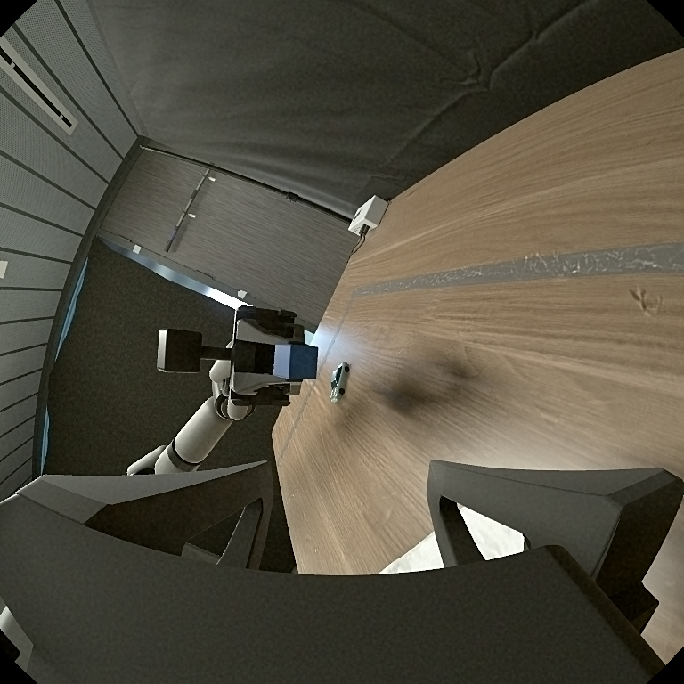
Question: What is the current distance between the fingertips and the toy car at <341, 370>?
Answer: about 43.8 cm

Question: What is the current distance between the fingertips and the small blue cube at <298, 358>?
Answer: about 14.2 cm

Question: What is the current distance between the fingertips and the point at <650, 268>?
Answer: about 21.7 cm

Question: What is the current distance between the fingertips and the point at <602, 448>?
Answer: about 14.9 cm

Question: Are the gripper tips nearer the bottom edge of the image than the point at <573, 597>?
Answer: no

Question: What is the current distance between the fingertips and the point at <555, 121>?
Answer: about 42.5 cm

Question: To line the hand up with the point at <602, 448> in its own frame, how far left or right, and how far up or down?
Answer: 14.5 cm to the right, 1.7 cm down

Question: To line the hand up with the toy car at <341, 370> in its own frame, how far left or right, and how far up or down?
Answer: 0.4 cm to the left, 4.5 cm down

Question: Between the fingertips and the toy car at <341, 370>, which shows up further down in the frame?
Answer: the fingertips

